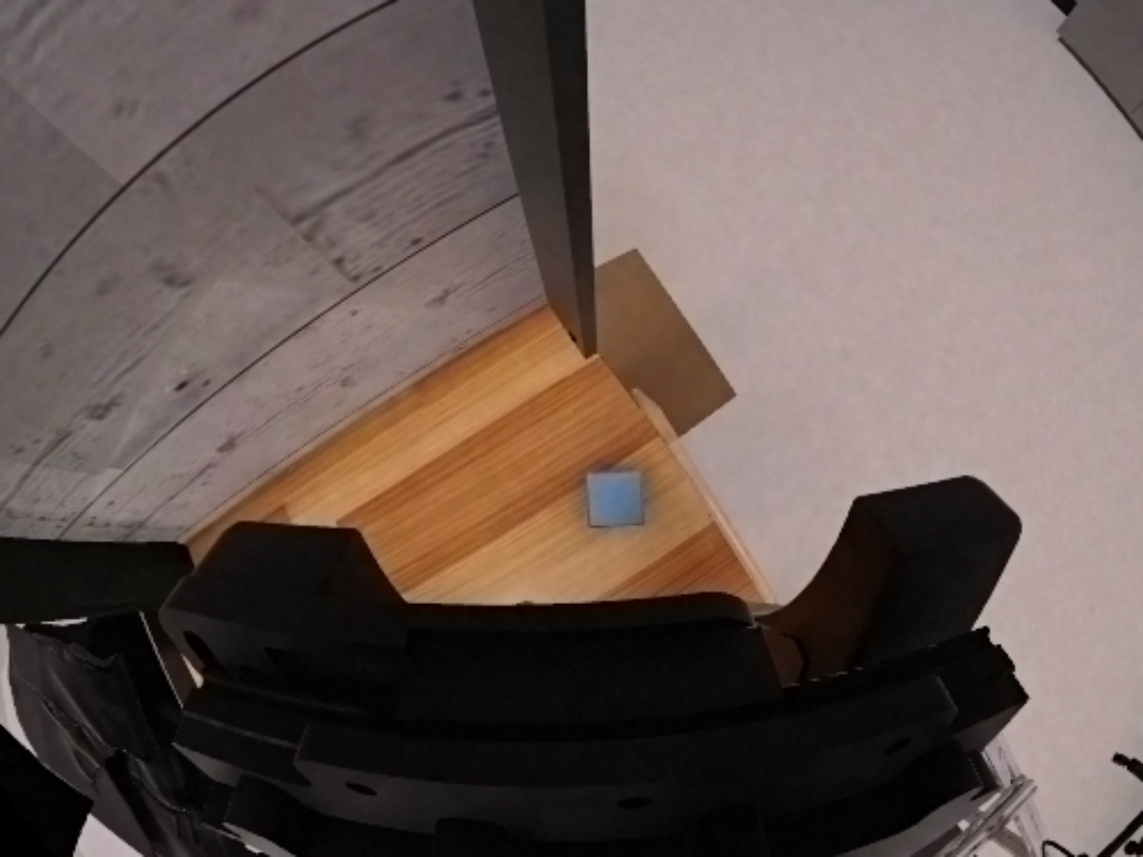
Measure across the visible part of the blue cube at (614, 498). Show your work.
True size ≈ 3.0 cm
Endpoints: (613, 471), (616, 527)
Size in the image = √((616 - 613)² + (527 - 471)²) = 56 px
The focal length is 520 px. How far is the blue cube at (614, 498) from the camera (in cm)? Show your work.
Distance from the camera = focal length × true size / size in the image = 520 × 3.0 / 56 = 27.9 cm
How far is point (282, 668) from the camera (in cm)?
3.7
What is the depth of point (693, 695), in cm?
3.2
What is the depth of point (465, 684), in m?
0.033
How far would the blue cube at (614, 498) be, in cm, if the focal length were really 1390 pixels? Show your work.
Distance from the camera = focal length × true size / size in the image = 1390 × 3.0 / 56 = 74.5 cm
